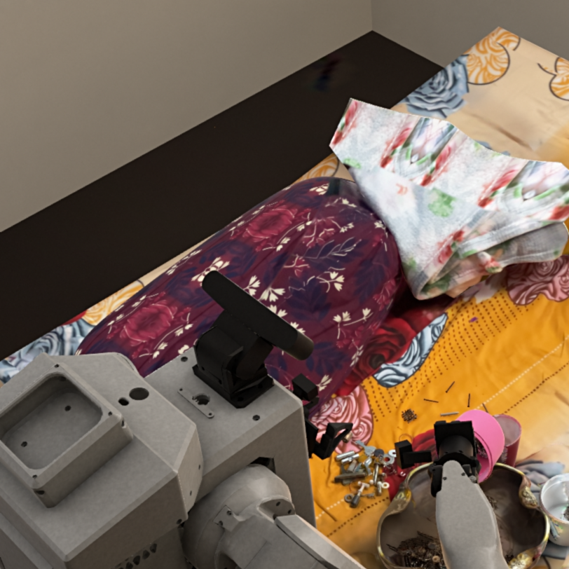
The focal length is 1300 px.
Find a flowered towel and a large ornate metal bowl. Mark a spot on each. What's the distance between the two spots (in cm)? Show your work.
Flowered towel: pixel (513, 210), depth ≈ 268.6 cm
Large ornate metal bowl: pixel (408, 513), depth ≈ 240.2 cm
Difference in the image plane ≈ 63.7 cm
Depth difference = 268.6 − 240.2 = 28.4 cm
Distance = √(difference in the image plane² + depth difference²) = √(63.7² + 28.4²) = 69.7 cm
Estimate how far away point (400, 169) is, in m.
2.778
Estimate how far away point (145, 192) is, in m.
3.961
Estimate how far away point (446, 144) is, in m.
2.814
